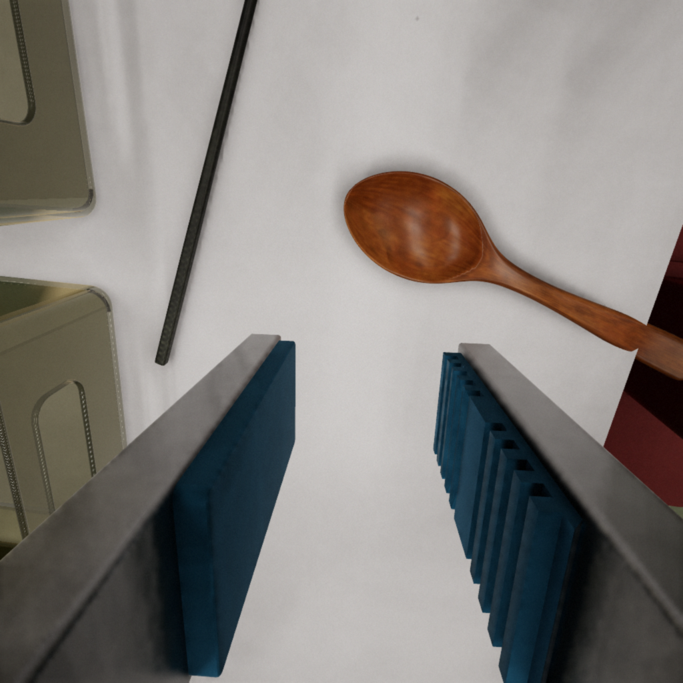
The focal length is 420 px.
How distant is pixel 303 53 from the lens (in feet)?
0.567

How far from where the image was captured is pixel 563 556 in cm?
3.4

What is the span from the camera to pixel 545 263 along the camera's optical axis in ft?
0.631

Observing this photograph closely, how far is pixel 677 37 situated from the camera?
159 mm

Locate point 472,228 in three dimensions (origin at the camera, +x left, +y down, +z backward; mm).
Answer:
(-57, -49, -184)

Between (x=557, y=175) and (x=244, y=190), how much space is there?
0.453 feet

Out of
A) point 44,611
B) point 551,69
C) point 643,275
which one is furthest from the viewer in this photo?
point 643,275

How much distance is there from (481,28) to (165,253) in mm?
168

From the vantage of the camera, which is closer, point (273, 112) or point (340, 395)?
point (273, 112)

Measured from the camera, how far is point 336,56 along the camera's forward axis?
172 mm

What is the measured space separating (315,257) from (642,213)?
14.5 cm

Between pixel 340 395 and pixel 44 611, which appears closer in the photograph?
pixel 44 611

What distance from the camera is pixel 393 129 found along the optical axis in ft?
0.590

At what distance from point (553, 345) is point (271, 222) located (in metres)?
0.148

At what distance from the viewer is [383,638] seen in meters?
0.286

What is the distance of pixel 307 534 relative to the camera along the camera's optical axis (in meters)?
0.262

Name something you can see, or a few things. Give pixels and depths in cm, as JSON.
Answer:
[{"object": "black chopstick", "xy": [187, 259], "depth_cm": 20.1}, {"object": "brown wooden spoon", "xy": [429, 234], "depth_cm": 19.1}]

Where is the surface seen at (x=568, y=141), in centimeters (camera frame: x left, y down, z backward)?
(-9.4, -8.3, -17.5)
